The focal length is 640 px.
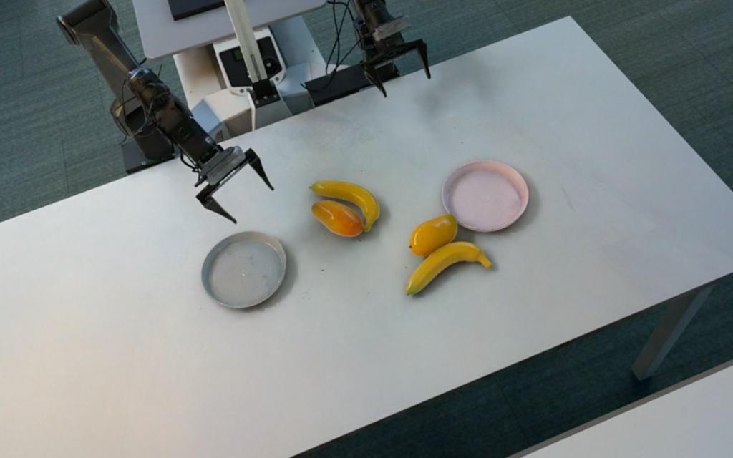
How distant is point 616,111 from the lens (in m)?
1.468

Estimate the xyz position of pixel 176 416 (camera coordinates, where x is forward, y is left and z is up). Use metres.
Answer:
(1.195, 0.357, -0.352)

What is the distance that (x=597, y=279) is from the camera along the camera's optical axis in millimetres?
1243

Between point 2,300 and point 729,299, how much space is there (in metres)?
2.007

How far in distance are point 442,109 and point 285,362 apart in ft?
2.351

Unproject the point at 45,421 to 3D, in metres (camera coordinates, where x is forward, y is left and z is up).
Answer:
(1.221, 0.617, -0.371)

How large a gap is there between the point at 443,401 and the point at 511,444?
22.8 cm

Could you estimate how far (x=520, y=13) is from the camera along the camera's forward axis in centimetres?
280.9

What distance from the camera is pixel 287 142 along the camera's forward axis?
5.059 ft

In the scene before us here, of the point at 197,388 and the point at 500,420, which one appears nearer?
the point at 197,388

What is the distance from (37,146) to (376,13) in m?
1.923

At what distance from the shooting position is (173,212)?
1.467 metres

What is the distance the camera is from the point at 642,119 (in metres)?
1.447

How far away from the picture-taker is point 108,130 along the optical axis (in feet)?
8.937

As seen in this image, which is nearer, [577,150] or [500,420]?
[577,150]

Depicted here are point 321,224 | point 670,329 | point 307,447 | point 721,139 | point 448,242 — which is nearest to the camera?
point 307,447

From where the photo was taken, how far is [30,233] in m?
1.484
